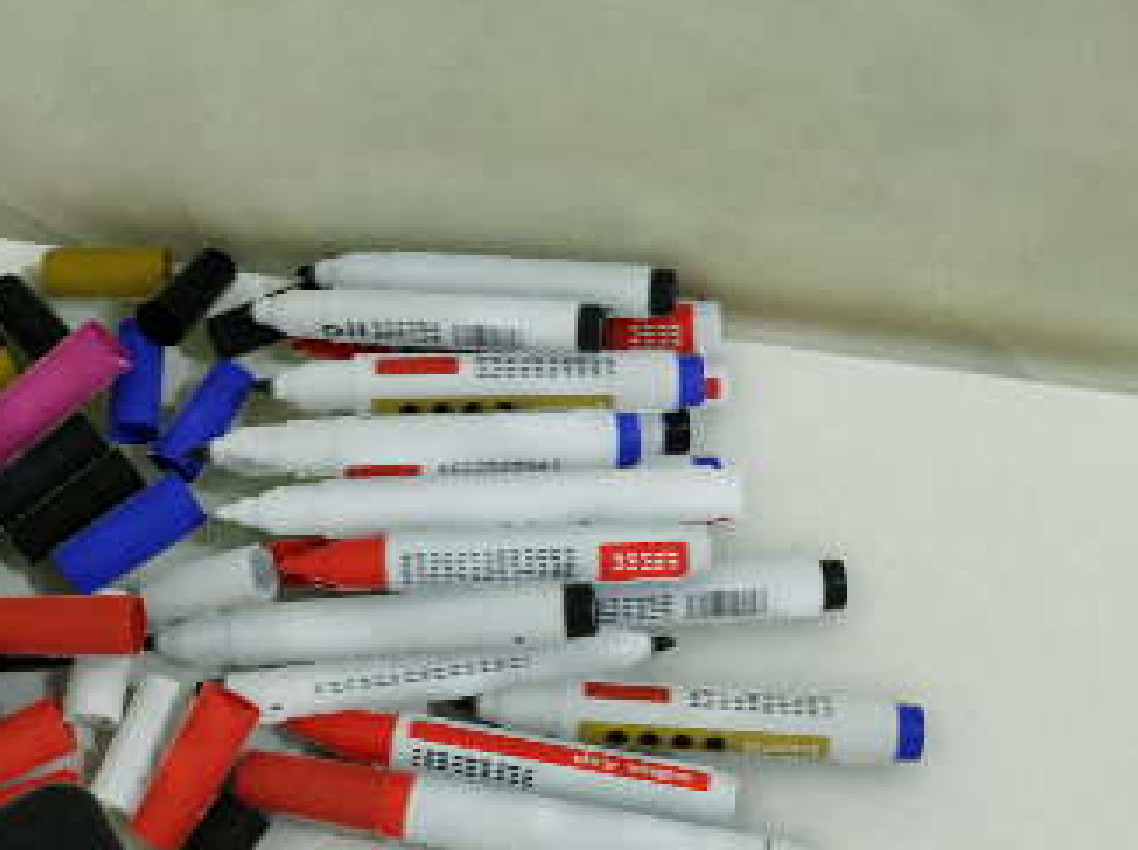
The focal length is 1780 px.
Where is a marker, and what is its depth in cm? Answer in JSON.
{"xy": [379, 515], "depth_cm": 49.4}
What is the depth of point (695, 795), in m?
0.480
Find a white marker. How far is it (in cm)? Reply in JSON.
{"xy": [390, 690], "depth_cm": 49.0}
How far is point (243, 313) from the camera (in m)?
0.530
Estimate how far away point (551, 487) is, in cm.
49.9
